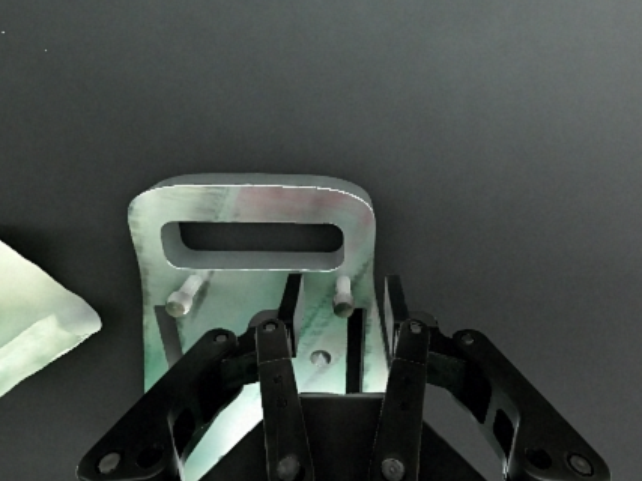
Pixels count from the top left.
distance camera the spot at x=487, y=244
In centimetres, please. 20 centimetres
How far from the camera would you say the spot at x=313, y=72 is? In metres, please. 0.17 metres
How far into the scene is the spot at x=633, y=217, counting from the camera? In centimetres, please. 19 centimetres
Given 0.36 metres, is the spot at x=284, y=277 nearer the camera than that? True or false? true
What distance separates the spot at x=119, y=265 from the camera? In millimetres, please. 226 millimetres
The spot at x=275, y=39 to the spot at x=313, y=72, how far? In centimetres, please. 2 centimetres
